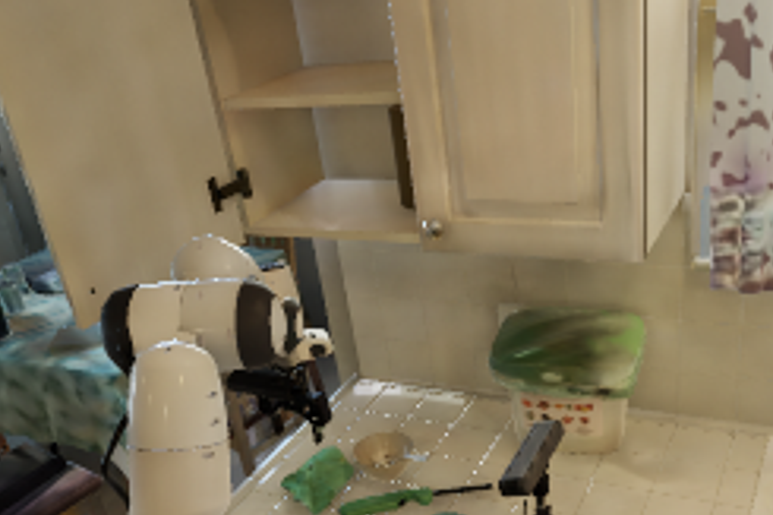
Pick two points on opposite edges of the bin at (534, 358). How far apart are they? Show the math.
Actual size: about 26.8 cm
Edges: (492, 374), (636, 385)
Apparent size = sqrt((636 - 492)^2 + (385 - 374)^2) = 144 px
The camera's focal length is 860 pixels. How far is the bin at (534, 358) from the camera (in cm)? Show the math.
Distance = focal length * actual size / apparent size = 860 * 26.8 / 144 = 160.1 cm
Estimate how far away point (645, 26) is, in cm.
117.1
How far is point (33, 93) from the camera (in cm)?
125.9
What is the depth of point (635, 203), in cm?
127.3
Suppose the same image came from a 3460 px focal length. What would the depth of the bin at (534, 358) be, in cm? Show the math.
Distance = focal length * actual size / apparent size = 3460 * 26.8 / 144 = 643.9 cm
